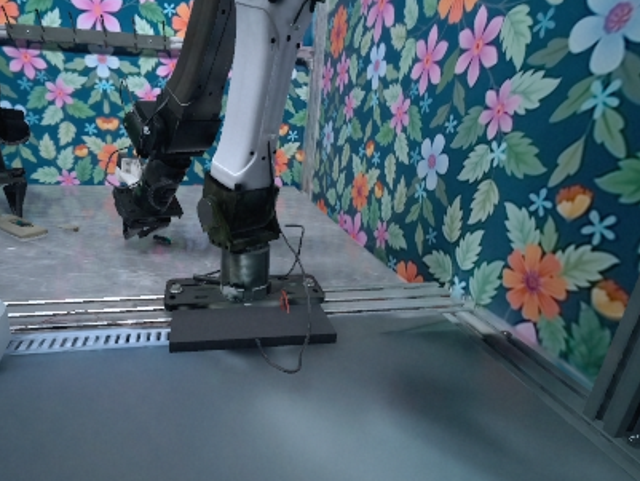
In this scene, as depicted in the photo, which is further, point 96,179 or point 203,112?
point 96,179

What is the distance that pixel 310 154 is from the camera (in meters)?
1.25

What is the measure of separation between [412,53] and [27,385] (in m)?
0.75

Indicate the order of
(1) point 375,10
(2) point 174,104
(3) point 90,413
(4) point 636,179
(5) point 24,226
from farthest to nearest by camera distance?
1. (1) point 375,10
2. (5) point 24,226
3. (2) point 174,104
4. (4) point 636,179
5. (3) point 90,413

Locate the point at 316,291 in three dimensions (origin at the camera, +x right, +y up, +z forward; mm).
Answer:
(-9, -67, 516)

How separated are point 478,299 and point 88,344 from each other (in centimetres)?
50.3

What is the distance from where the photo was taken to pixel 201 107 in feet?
1.56

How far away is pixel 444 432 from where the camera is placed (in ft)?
1.12

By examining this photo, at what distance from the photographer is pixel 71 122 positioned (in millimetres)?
1030

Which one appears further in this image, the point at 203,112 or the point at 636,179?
the point at 203,112

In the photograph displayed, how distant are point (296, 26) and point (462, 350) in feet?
1.24

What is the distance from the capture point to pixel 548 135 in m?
0.47

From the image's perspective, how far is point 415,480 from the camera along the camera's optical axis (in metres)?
0.29

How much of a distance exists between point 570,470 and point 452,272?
33.8cm

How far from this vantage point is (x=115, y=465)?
0.26m

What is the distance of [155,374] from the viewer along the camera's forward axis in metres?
0.35

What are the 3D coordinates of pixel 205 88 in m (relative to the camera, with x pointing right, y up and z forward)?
(-0.141, 0.183, 0.458)
